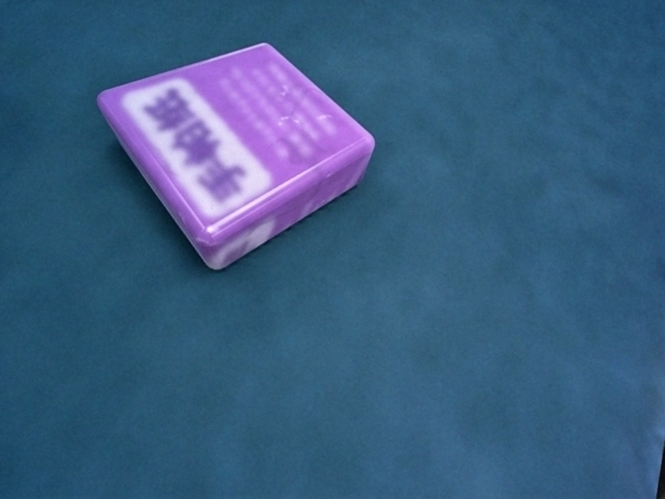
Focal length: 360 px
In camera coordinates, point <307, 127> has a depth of 12 centimetres.
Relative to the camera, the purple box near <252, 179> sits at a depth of 11 centimetres.
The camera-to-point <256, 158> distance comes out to 11 centimetres.
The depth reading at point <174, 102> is 12 centimetres.
